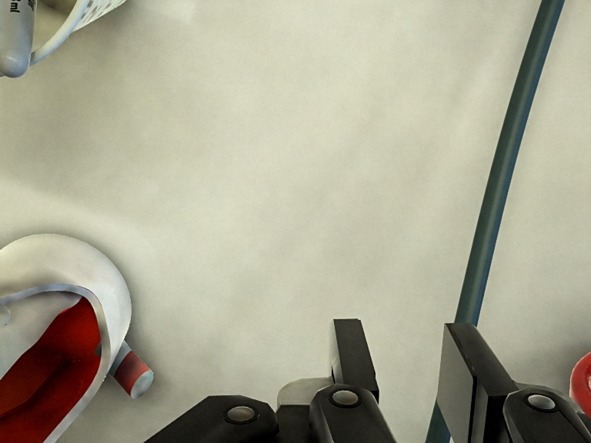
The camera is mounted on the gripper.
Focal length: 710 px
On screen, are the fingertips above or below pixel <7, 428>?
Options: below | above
above
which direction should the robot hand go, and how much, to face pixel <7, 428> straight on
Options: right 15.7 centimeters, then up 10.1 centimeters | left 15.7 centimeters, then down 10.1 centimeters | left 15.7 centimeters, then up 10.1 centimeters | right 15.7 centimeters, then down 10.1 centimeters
left 15.7 centimeters, then down 10.1 centimeters
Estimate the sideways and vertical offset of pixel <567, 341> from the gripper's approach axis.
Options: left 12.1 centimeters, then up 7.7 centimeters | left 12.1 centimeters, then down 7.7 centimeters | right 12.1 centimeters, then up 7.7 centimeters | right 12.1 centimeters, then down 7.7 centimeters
right 12.1 centimeters, then down 7.7 centimeters
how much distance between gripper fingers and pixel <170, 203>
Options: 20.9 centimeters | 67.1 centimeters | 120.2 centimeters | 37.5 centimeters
20.9 centimeters
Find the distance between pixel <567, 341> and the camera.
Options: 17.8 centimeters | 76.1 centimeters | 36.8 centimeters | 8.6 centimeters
36.8 centimeters
